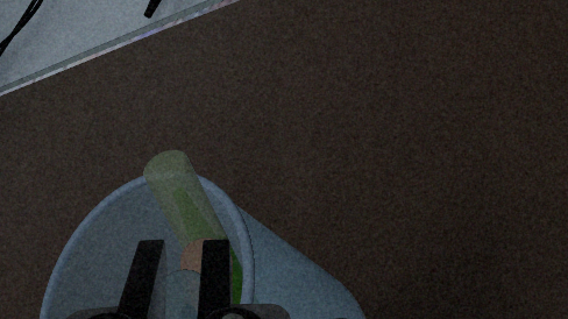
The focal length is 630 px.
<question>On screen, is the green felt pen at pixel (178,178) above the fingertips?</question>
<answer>yes</answer>
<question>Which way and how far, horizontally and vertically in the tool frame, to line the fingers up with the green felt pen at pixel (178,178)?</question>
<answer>left: 0.005 m, up: 0.017 m</answer>
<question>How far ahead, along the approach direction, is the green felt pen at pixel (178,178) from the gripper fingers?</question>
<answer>0.028 m</answer>
